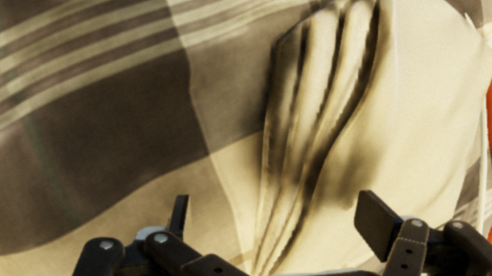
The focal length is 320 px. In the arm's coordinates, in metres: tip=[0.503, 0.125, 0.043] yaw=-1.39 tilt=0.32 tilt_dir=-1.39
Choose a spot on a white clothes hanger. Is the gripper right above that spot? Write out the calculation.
White clothes hanger: pixel (483, 171)
Going straight down, the gripper lands at: (266, 193)
Gap right in the picture ~ 0.217 m
Gap up in the picture ~ -0.012 m, after correcting for the viewing angle (in raw pixels, the point is above the landing spot)
Picture right, in the arm's axes = (cos(yaw), sin(yaw)) = (cos(-1.39), sin(-1.39)) = (0.180, -0.984)
Picture up, in the arm's axes = (-sin(yaw), cos(yaw)) = (0.984, 0.180)
Move = gap right * picture right + gap up * picture up = 0.217 * (0.180, -0.984) + (-0.012) * (0.984, 0.180) = (0.027, -0.216) m
Target = tip + move = (0.503, 0.125) + (0.027, -0.216) = (0.530, -0.091) m
Distance to move = sqrt(0.027**2 + (-0.216)**2) = 0.218 m
Lined up (within 0.02 m)? 0.218 >= 0.02, so no
